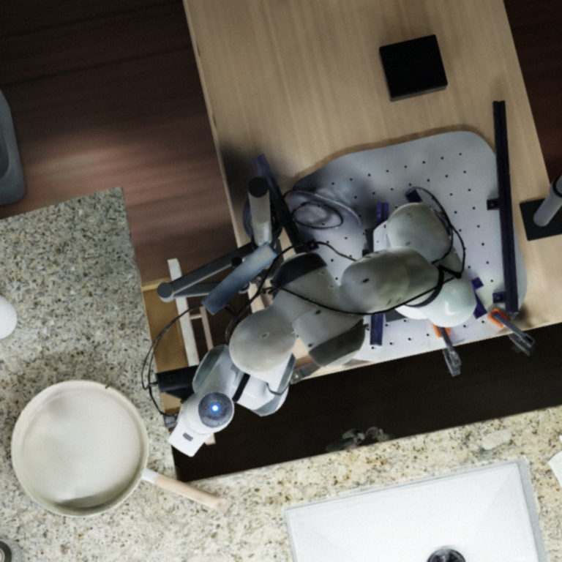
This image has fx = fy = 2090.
Which is farther away in this picture, point 279,324 or point 513,197?
Answer: Point 513,197
At what distance from the camera does the cream pan at 94,467 appear in m?
Answer: 4.39 meters
I want the one farther from the camera, point 485,171 or point 328,299.
Answer: Point 485,171
Point 240,107 is how far from the camera in m?
Answer: 4.50 meters
Between point 486,544 and the cream pan at 94,467, what's the distance in m?
Answer: 0.87 meters
Does the gap between the lens and point 58,511 exceed 10 meters? Return a boolean.
Answer: False
Please tell me the depth of point 486,544 as seen from the camera. [m]
Answer: 4.53 meters
